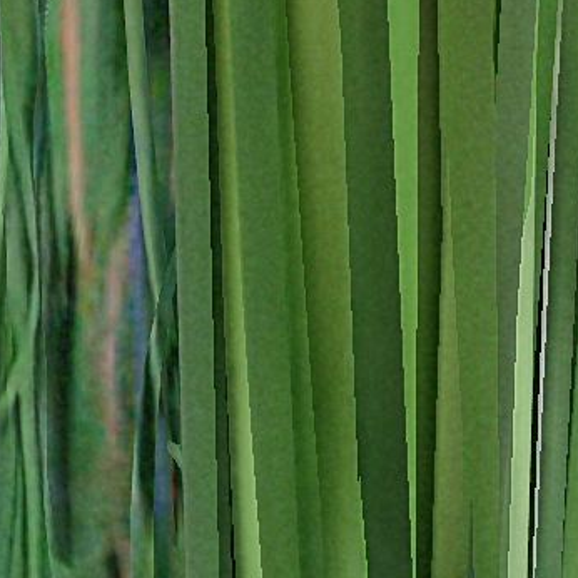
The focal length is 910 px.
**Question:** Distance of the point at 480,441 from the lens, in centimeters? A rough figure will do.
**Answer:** ~9 cm

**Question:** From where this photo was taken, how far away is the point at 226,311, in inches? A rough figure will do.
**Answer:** ~3 in

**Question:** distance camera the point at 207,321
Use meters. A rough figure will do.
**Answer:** ~0.09 m

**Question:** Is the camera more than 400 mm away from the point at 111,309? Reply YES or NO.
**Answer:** NO

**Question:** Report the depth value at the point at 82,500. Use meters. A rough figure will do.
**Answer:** ~0.23 m

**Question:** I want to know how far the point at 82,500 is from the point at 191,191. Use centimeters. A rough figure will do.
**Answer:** ~16 cm

